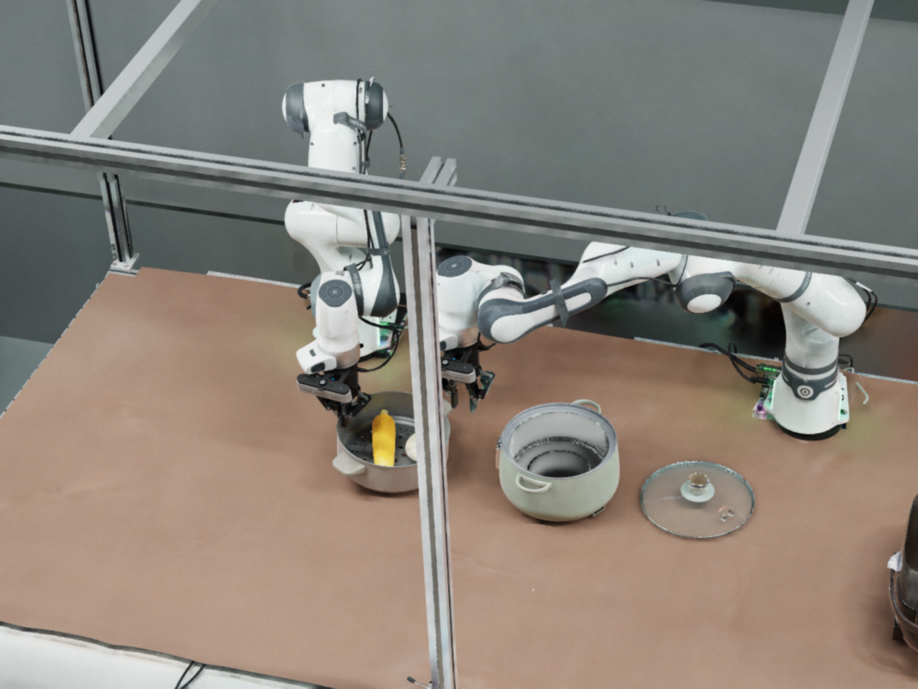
> Across, is the green pot @ (548, 465) bigger than 0.1 m?
yes
> depth from camera for the clear glass pot lid @ (688, 492)
Report lengths in m. A rough figure will do. Leave out the unit.
4.3
> How far is the green pot @ (548, 465) from where the picture was taken, in m? A rough figure will do. Leave out the unit.
4.3
> the depth at the yellow corn @ (384, 420), in m? A rough figure will do. Leave out the unit.
4.4
